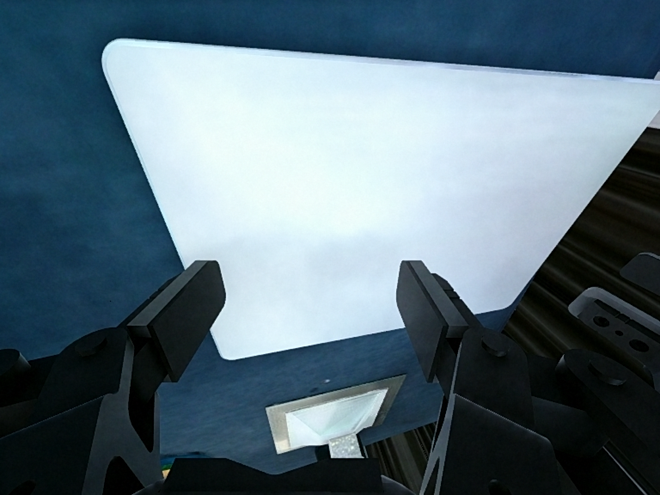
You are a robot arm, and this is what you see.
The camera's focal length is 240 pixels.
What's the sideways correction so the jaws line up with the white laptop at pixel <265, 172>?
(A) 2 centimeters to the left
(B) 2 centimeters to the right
A
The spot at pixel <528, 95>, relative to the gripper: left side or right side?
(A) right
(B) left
A
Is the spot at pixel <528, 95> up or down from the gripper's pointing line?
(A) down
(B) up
B
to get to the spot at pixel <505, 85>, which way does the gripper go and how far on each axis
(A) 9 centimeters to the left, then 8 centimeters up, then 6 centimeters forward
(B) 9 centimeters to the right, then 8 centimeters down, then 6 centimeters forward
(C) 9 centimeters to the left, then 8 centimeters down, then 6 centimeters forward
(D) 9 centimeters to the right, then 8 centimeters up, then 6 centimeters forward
D
